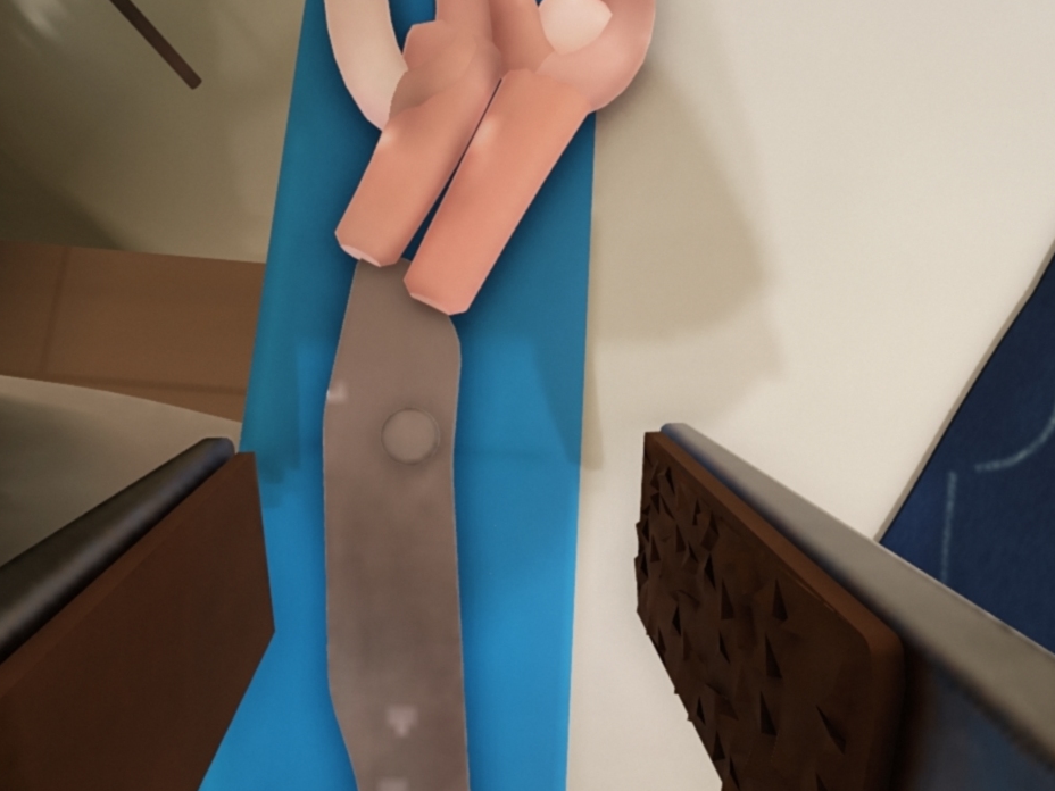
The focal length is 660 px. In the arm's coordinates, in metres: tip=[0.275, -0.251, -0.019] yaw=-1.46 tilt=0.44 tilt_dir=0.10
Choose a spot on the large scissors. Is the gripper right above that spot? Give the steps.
Large scissors: pixel (403, 772)
Where the gripper would land: (458, 538)
Error right in the picture ≈ -0.010 m
Error up in the picture ≈ -0.036 m
Picture right, in the arm's axes = (cos(yaw), sin(yaw)) = (cos(-1.46), sin(-1.46)) = (0.111, -0.994)
Picture up, in the arm's axes = (-sin(yaw), cos(yaw)) = (0.994, 0.111)
Move = error right · picture right + error up · picture up = -0.010 · (0.111, -0.994) + (-0.036) · (0.994, 0.111) = (-0.037, 0.006) m
Goal = tip + move = (0.275, -0.251) + (-0.037, 0.006) = (0.238, -0.245) m
Distance to move = √((-0.037)² + 0.006²) = 0.037 m
Lined up (within 0.02 m)? 0.037 ≥ 0.02, so no
